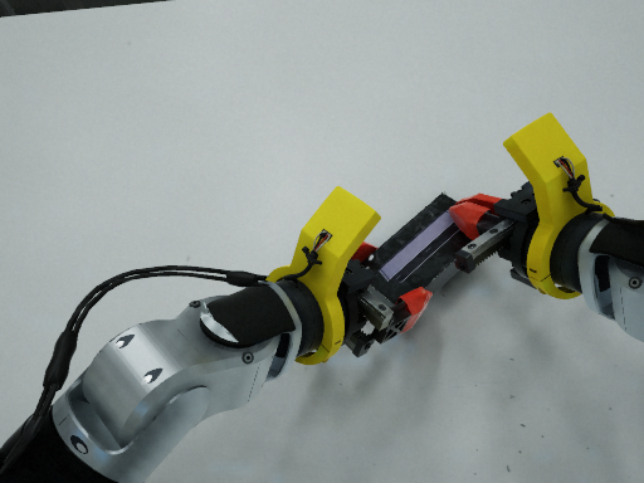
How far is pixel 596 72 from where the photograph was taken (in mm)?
540

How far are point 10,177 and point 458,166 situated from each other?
49.8 centimetres

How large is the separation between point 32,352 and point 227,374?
268 millimetres

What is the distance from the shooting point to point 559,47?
22.56 inches

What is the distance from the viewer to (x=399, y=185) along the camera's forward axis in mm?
484

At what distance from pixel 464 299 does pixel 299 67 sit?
369mm

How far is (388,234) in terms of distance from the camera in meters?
0.452

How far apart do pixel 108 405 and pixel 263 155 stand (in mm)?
351

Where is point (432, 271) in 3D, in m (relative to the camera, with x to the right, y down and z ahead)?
(0.087, 0.023, 0.394)

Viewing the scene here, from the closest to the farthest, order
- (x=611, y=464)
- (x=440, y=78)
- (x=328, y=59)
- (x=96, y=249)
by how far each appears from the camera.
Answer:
(x=611, y=464) < (x=96, y=249) < (x=440, y=78) < (x=328, y=59)

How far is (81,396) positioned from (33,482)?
56mm

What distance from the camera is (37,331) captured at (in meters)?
0.442

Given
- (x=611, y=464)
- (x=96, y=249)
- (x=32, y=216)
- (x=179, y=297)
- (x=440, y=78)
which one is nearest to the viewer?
(x=611, y=464)

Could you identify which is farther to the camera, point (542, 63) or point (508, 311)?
point (542, 63)

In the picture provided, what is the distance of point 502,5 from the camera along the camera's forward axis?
636 mm

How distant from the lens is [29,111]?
640 millimetres

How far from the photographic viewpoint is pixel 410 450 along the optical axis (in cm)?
34.4

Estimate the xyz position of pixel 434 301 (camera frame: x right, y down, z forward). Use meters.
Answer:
(0.092, 0.049, 0.407)

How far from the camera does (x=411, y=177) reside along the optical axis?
1.600ft

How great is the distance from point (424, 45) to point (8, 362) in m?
0.555

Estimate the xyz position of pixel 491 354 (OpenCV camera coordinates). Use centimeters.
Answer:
(12.8, 8.5, 37.5)

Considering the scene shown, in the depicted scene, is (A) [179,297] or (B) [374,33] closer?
(A) [179,297]

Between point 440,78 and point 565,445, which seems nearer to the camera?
point 565,445
